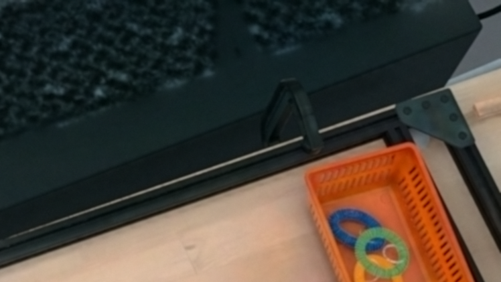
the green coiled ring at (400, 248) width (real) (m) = 0.05
